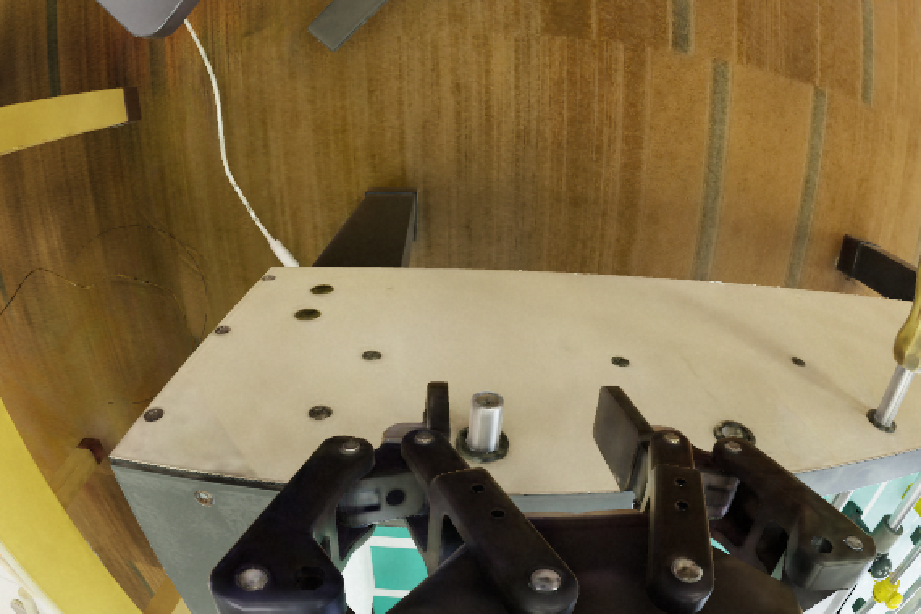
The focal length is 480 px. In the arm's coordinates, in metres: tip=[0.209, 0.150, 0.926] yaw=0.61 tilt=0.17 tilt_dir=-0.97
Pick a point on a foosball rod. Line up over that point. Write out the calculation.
Foosball rod: at (485, 406)
Where the gripper would land: (457, 152)
Error right in the image: about -0.008 m (measured in the arm's xy plane; from this camera angle, the point appears right of the landing spot)
Error up in the image: about -0.029 m
Image right, in the arm's axes = (cos(yaw), sin(yaw)) = (cos(0.61), sin(0.61)) = (0.820, 0.573)
Image up, in the arm's axes = (-sin(yaw), cos(yaw)) = (-0.573, 0.820)
Move = error right * image right + error up * image up = -0.008 * (0.820, 0.573) + (-0.029) * (-0.573, 0.820) = (0.010, -0.028) m
Target = tip + move = (0.209, 0.150) + (0.010, -0.028) = (0.219, 0.122) m
Length of the move = sqrt(0.010^2 + (-0.028)^2) = 0.030 m
Lined up already (within 0.02 m)? 0.030 >= 0.02, so no
